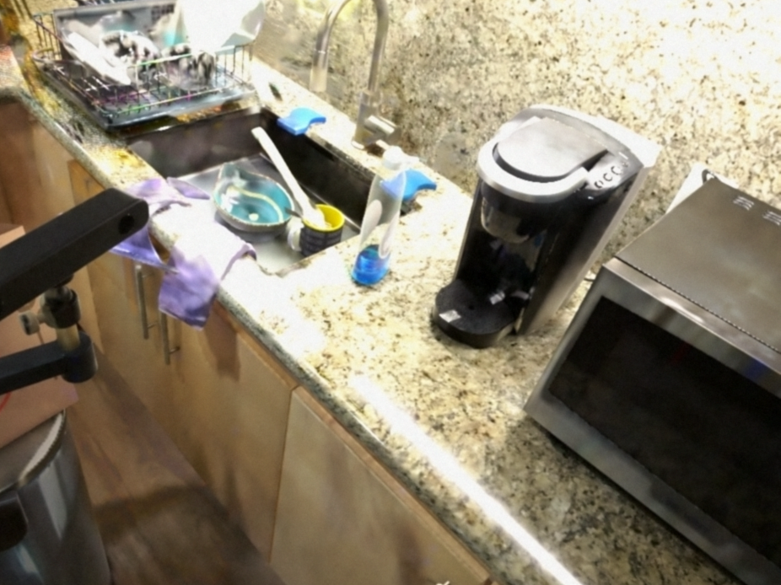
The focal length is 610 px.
At what distance from the camera does the purple cloth @ [159, 192] appear in centimeters? Just the number.
112.5
Along its longest axis, how long is the coffee maker @ [517, 199] in centimeters? Just the number.
29.3
the coffee maker @ [517, 199] how wide
[centimeters] Just the number.
20.0
Depth estimate for the door @ [352, 557], please. [centimeters] Just the number.
108.1
Between the steel trash can @ [13, 544] and the purple cloth @ [159, 192], how far is it in centimeters? Just the number.
62.9
Measure how far the coffee maker @ [517, 199] and the door @ [352, 557] are from each other. [centimeters] Just the number.
68.3
